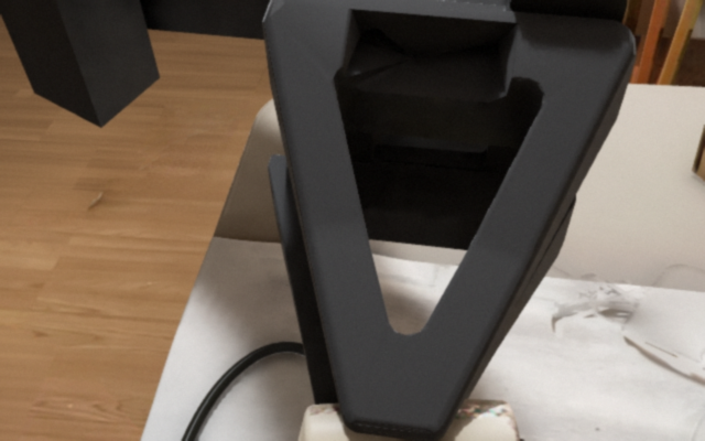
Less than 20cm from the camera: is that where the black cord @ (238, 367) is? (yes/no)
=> No.
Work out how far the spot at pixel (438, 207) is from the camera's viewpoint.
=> 17.7cm.
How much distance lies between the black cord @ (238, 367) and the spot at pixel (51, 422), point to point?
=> 102.0cm.
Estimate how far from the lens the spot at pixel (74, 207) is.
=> 177.4cm.
